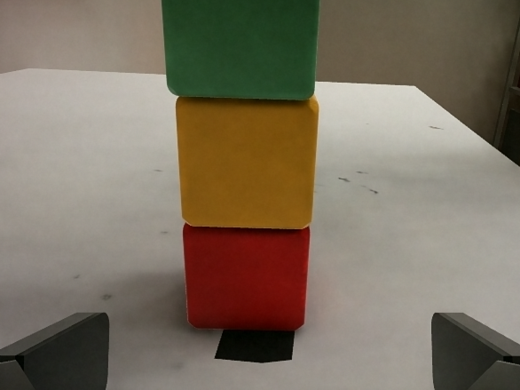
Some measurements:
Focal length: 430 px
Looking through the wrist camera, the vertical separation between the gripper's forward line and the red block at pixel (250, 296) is 4 mm up.
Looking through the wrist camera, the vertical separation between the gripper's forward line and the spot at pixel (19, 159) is 81 mm up.
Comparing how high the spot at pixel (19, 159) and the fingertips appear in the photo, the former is higher.
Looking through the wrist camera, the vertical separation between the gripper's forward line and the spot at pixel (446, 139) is 116 mm up.
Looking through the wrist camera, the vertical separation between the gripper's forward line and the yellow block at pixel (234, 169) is 51 mm up.
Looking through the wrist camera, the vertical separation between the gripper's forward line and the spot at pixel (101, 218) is 33 mm up.
